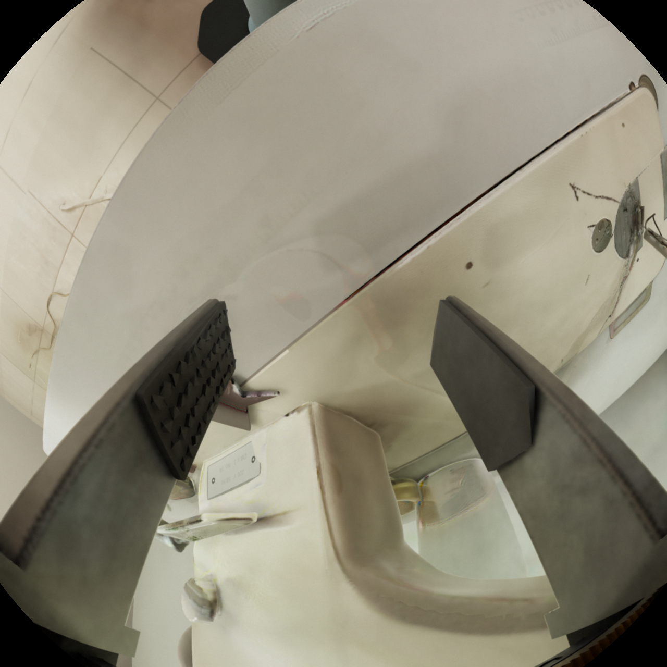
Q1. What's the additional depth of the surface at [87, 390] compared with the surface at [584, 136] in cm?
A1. approximately 7.1 centimetres

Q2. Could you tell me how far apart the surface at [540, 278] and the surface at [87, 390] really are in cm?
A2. approximately 31.1 centimetres

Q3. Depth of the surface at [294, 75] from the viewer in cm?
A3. approximately 7.3 centimetres

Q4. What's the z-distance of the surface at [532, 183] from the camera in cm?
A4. approximately 10.2 centimetres

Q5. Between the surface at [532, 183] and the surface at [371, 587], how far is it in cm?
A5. approximately 19.4 centimetres

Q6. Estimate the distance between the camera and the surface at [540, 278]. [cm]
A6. approximately 13.6 centimetres

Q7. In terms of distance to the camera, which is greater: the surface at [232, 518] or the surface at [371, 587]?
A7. the surface at [232, 518]

